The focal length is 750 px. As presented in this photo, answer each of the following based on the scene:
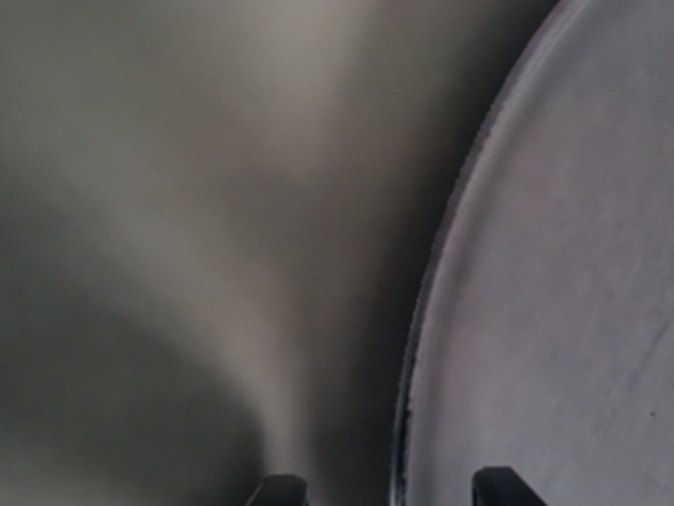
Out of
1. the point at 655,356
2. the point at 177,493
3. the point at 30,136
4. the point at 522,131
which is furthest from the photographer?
the point at 655,356

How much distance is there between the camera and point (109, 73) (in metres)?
0.094

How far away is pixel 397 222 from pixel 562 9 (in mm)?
43

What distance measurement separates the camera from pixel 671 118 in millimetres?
169

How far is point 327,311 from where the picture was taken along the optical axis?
12.1 cm

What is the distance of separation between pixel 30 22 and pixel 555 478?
0.139 metres

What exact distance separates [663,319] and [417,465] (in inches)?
3.49

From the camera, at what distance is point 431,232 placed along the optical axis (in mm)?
131

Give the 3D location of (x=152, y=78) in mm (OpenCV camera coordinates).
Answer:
(-23, -22, 97)

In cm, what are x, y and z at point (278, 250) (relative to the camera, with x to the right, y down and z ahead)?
(-0.9, 0.0, 11.3)

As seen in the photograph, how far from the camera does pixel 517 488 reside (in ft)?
0.339

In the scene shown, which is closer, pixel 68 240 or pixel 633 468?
pixel 68 240

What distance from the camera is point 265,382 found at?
0.383 feet

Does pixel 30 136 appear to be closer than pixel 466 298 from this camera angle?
Yes

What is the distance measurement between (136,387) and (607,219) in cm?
10.6

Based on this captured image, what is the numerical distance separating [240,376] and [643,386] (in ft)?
0.379

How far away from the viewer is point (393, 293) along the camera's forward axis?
129mm

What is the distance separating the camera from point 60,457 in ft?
0.328

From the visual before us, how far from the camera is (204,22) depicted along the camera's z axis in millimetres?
100

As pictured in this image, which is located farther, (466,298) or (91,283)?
(466,298)

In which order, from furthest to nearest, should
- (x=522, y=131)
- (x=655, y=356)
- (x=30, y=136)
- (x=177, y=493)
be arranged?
(x=655, y=356), (x=522, y=131), (x=177, y=493), (x=30, y=136)

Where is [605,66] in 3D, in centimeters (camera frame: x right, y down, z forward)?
(5.5, -3.8, 14.9)
